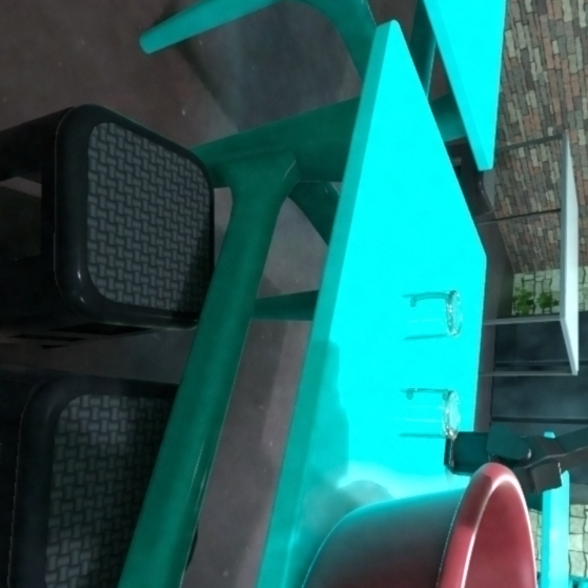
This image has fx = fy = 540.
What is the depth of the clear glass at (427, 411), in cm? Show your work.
Actual size ≈ 9.3 cm
Edges: (389, 410), (460, 412)
Apparent size = √((460 - 389)² + (412 - 410)²) = 71 px
Depth = focal length × actual size / apparent size = 540 × 9.3 / 71 = 70.7 cm
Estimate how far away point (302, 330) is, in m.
1.87
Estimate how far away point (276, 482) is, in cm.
170.4
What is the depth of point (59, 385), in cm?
60.5
